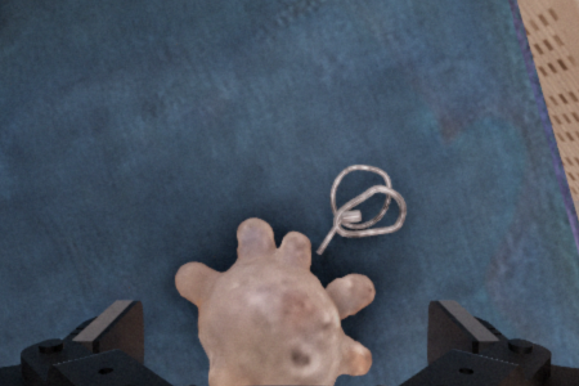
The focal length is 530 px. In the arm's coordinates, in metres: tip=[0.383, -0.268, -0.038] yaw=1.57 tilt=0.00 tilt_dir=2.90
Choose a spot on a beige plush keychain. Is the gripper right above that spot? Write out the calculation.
Beige plush keychain: at (247, 342)
Going straight down, the gripper lands at: (285, 295)
Gap right in the picture ≈ -0.014 m
Gap up in the picture ≈ -0.016 m
Picture right, in the arm's axes = (cos(yaw), sin(yaw)) = (cos(1.57), sin(1.57)) = (0.001, 1.000)
Picture up, in the arm's axes = (-sin(yaw), cos(yaw)) = (-1.000, 0.001)
Move = gap right · picture right + gap up · picture up = -0.014 · (0.001, 1.000) + (-0.016) · (-1.000, 0.001) = (0.016, -0.014) m
Target = tip + move = (0.383, -0.268) + (0.016, -0.014) = (0.399, -0.282) m
Distance to move = √(0.016² + (-0.014)²) = 0.021 m
Lined up (within 0.02 m)? 0.021 ≥ 0.02, so no
